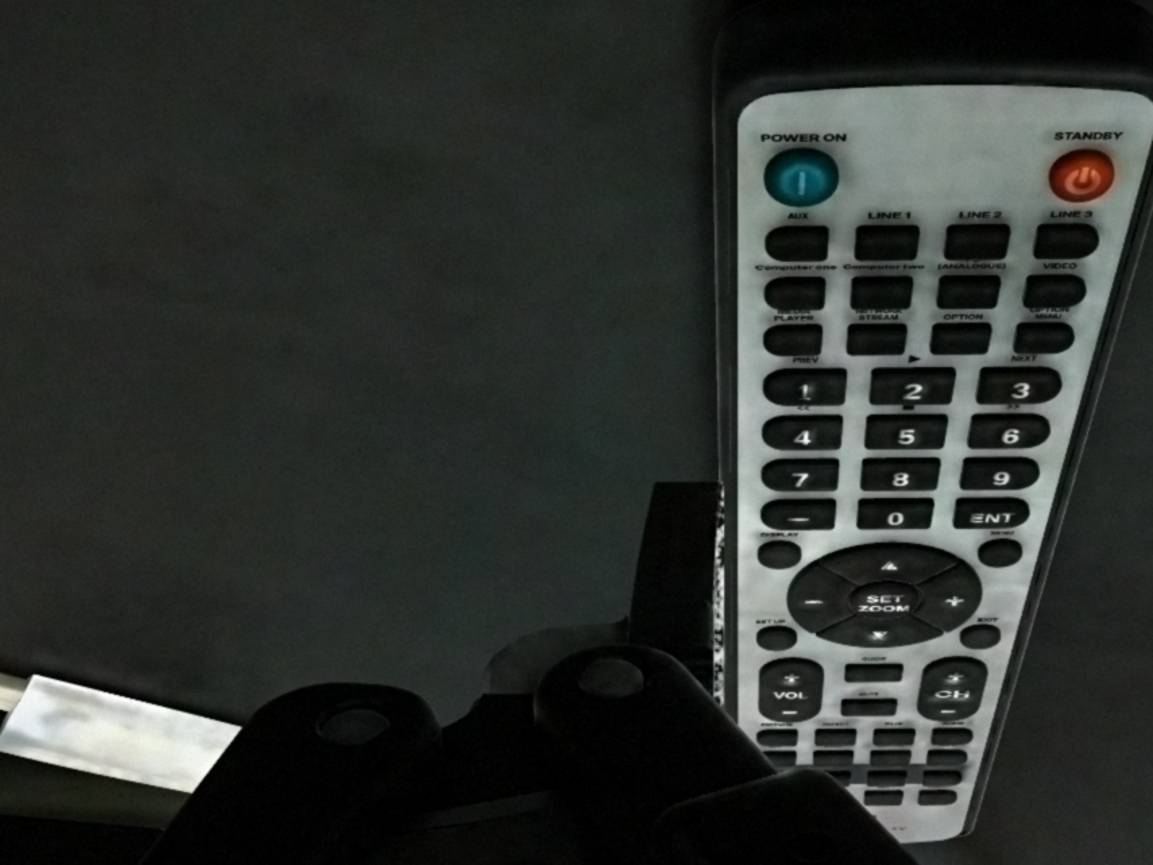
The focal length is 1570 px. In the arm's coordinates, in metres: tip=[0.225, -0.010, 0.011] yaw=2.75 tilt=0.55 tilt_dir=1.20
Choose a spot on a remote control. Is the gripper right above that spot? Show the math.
Remote control: pixel (964, 239)
Going straight down, the gripper lands at: (984, 308)
Gap right in the picture: about -0.004 m
Gap up in the picture: about 0.012 m
Picture right, in the arm's axes = (cos(yaw), sin(yaw)) = (cos(2.75), sin(2.75)) = (-0.924, 0.382)
Picture up, in the arm's axes = (-sin(yaw), cos(yaw)) = (-0.382, -0.924)
Move = gap right * picture right + gap up * picture up = -0.004 * (-0.924, 0.382) + 0.012 * (-0.382, -0.924) = (-0.001, -0.013) m
Goal = tip + move = (0.225, -0.010) + (-0.001, -0.013) = (0.224, -0.023) m
Length of the move = sqrt((-0.001)^2 + (-0.013)^2) = 0.013 m
Lined up (within 0.02 m)? 0.013 < 0.02, so yes
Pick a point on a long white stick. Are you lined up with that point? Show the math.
Long white stick: pixel (68, 714)
Going straight down, the gripper lands at: (984, 308)
Gap right in the picture: about -0.162 m
Gap up in the picture: about -0.136 m
Picture right, in the arm's axes = (cos(yaw), sin(yaw)) = (cos(2.75), sin(2.75)) = (-0.924, 0.382)
Picture up, in the arm's axes = (-sin(yaw), cos(yaw)) = (-0.382, -0.924)
Move = gap right * picture right + gap up * picture up = -0.162 * (-0.924, 0.382) + (-0.136) * (-0.382, -0.924) = (0.202, 0.064) m
Goal = tip + move = (0.225, -0.010) + (0.202, 0.064) = (0.427, 0.054) m
Length of the move = sqrt(0.202^2 + 0.064^2) = 0.212 m
Lined up (within 0.02 m)? 0.212 >= 0.02, so no
